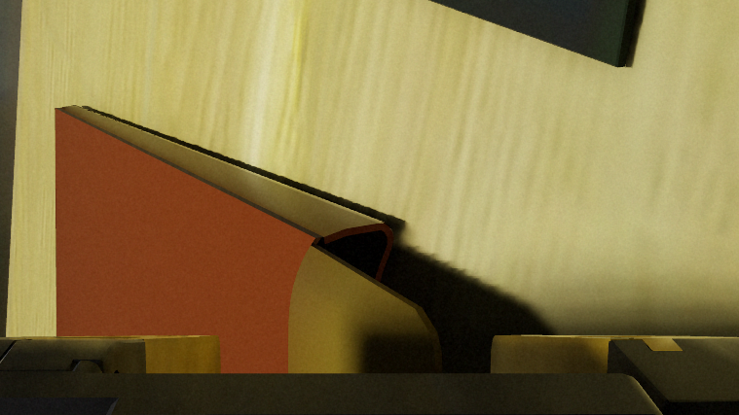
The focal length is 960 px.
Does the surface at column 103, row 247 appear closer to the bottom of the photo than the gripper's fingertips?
No.
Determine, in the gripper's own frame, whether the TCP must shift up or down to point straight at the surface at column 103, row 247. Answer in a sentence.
To aim directly at the surface at column 103, row 247, the end effector must shift, in its own frame, down.
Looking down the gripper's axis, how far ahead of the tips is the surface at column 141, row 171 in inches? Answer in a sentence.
Only counting the approach direction, the surface at column 141, row 171 is forward of the fingertip plane by 4.9 inches.
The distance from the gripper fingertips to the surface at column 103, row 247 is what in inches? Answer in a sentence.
From the end effector fingertips to the surface at column 103, row 247 it is 7.0 inches.
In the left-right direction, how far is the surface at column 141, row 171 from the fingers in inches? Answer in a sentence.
The lateral move that lines the hand up with the surface at column 141, row 171 is 2.4 inches left.
